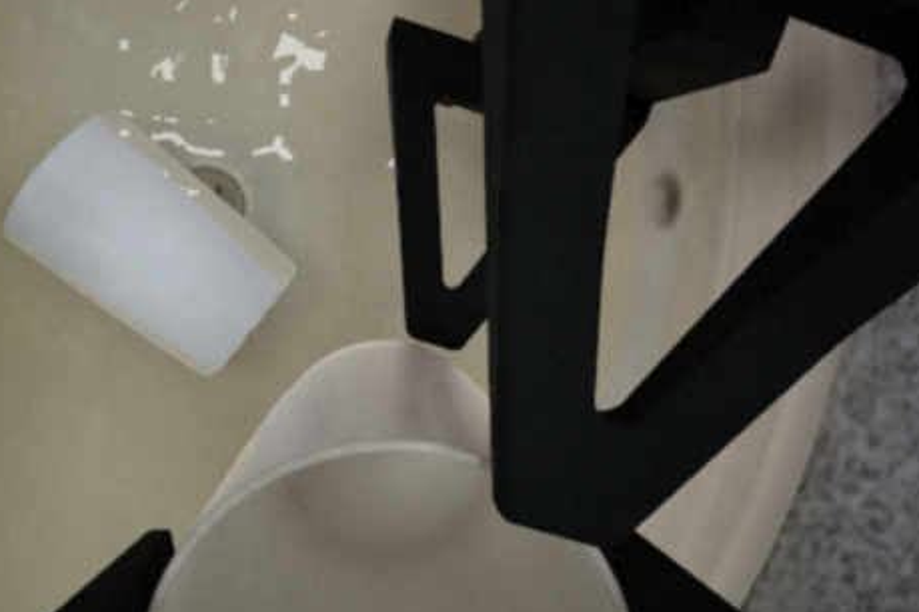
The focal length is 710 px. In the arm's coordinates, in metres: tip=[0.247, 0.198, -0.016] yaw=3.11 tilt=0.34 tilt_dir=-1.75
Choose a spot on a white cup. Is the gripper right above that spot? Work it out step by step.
White cup: at (181, 283)
Spot straight below the gripper: (364, 417)
Error right in the image: about -0.062 m
Error up in the image: about 0.027 m
Image right, in the arm's axes = (cos(yaw), sin(yaw)) = (cos(3.11), sin(3.11)) = (-1.000, 0.032)
Image up, in the arm's axes = (-sin(yaw), cos(yaw)) = (-0.032, -1.000)
Move = error right * image right + error up * image up = -0.062 * (-1.000, 0.032) + 0.027 * (-0.032, -1.000) = (0.061, -0.029) m
Goal = tip + move = (0.247, 0.198) + (0.061, -0.029) = (0.308, 0.169) m
Length of the move = sqrt(0.061^2 + (-0.029)^2) = 0.068 m
Lined up (within 0.02 m)? 0.068 >= 0.02, so no
